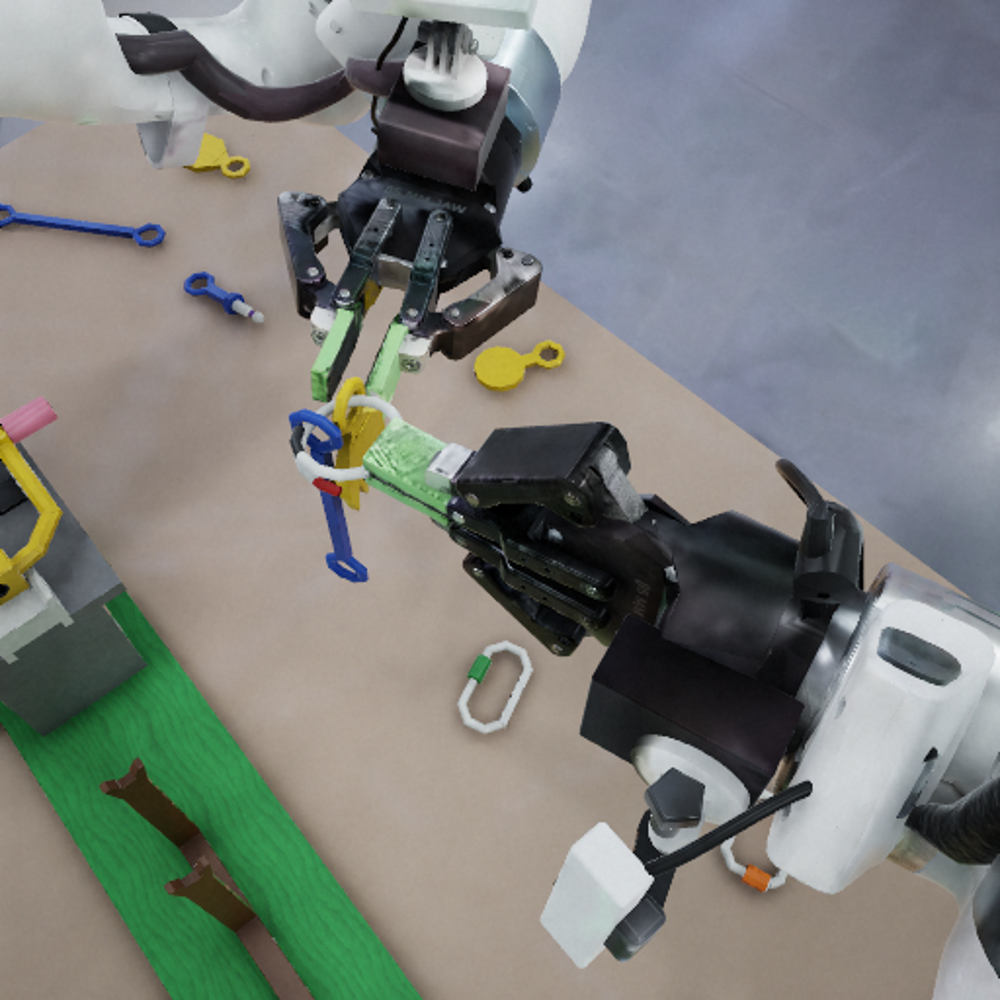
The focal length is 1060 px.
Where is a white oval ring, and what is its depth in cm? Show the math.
Pixel: (479, 672)
Endpoints: (473, 728), (513, 644)
Apparent span = √((513 − 473)² + (728 − 644)²) = 93 px
Real span ≈ 5.8 cm
Distance from the camera = focal length × real span / apparent span = 1060 × 5.8 / 93 = 66.1 cm
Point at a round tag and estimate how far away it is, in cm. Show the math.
Pixel: (508, 362)
Endpoints: (474, 375), (564, 352)
Apparent span = √((564 − 474)² + (375 − 352)²) = 93 px
Real span ≈ 6.8 cm
Distance from the camera = focal length × real span / apparent span = 1060 × 6.8 / 93 = 77.5 cm
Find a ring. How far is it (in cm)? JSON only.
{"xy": [305, 461], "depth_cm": 40.2}
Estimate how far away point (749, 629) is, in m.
0.330
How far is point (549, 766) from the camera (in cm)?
62.5
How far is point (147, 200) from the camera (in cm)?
86.0
